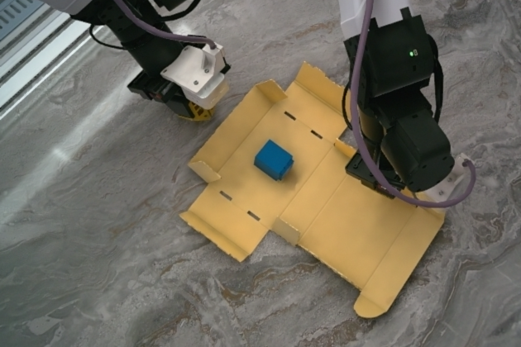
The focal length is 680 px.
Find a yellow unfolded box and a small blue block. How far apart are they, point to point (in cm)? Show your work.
Yellow unfolded box: pixel (313, 187), depth ≈ 90.3 cm
Small blue block: pixel (276, 162), depth ≈ 87.3 cm
Offset in the image plane ≈ 5.8 cm
Depth offset = 90.3 - 87.3 = 3.0 cm
Distance = √(offset in the image plane² + depth offset²) = √(5.8² + 3.0²) = 6.5 cm
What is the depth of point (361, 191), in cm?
91.0
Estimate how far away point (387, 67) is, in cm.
66.2
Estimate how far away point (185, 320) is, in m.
0.821
